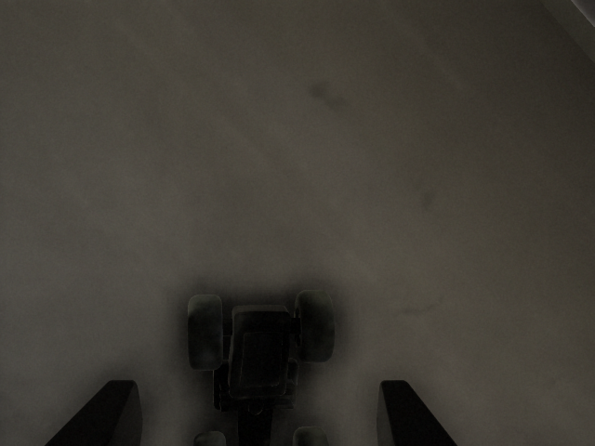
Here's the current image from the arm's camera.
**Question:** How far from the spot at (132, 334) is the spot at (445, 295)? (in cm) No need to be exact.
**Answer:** 6 cm

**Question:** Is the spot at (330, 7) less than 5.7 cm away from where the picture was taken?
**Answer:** no

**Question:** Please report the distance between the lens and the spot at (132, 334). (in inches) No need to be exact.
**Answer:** 5 in

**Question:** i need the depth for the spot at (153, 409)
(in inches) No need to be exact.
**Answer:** 5 in

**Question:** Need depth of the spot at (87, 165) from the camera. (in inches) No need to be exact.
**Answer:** 4 in

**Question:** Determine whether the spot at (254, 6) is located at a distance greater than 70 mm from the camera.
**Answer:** yes

